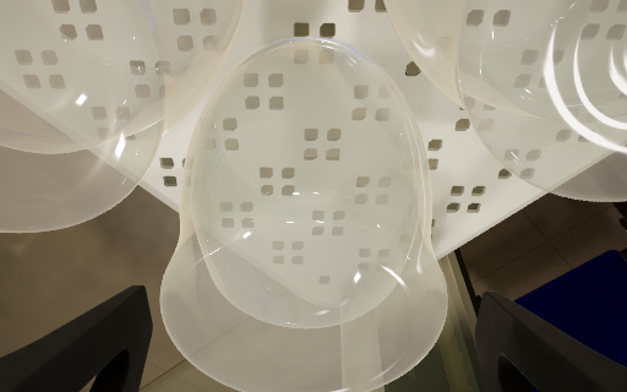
Question: Let me check the distance from point <583, 244> to the clear glass at <262, 221>. Report lengths in cm. Leave out the unit.
Answer: 140.3

Question: Is point <583, 244> more remote from the camera than the clear glass at <262, 221>? Return a boolean.
Answer: true

Question: How far are point <527, 266> and point <184, 154> from each other? Report lengths in cm. Leave out the unit.
Answer: 133.3

Question: Compute the depth of point <184, 154> in camera coordinates. Report lengths in cm. Leave out the unit.
Answer: 17.5

Question: Which is at less depth: point <560, 361> or point <126, 375>?
Answer: point <560, 361>

Question: Can you measure point <549, 339> to point <434, 163>? Report lengths in cm. Leave out the unit.
Answer: 14.3

